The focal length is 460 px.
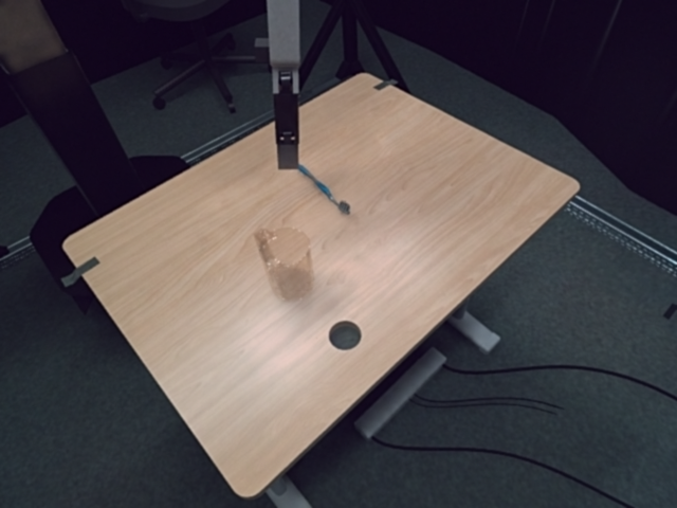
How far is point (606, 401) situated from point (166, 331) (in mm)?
1156

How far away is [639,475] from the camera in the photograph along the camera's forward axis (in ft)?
3.702

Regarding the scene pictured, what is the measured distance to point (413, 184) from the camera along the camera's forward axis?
89.8 cm

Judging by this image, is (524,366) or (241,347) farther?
(524,366)

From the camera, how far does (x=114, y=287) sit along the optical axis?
781 millimetres

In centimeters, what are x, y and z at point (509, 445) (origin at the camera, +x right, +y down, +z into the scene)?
(44.2, 49.4, 119.1)

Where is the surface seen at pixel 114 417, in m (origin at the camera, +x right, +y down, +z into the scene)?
(-0.633, 0.462, 1.301)

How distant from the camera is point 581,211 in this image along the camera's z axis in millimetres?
1609

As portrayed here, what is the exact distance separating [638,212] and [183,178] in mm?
1555

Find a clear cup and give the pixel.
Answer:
(285,250)

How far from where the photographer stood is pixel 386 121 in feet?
3.376

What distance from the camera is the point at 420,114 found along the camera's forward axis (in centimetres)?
103.7

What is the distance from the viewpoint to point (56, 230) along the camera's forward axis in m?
1.391

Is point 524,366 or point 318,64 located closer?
point 524,366

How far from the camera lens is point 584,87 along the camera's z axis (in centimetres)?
179.2

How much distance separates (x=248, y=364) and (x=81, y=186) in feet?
2.648

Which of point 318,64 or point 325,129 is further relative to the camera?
point 318,64

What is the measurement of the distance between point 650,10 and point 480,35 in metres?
0.754
